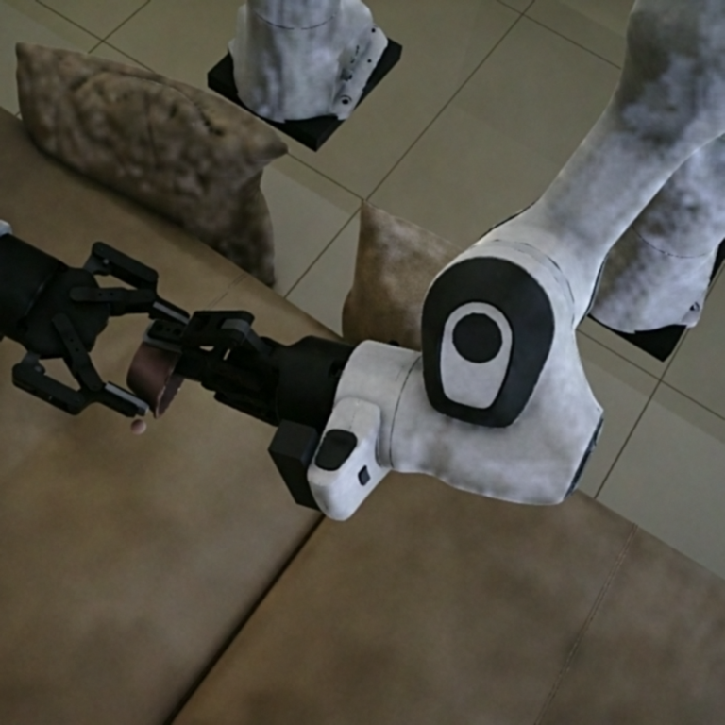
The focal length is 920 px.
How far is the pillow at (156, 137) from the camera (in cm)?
111.5
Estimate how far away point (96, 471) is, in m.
0.99
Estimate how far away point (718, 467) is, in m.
1.51
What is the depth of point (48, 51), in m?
1.11
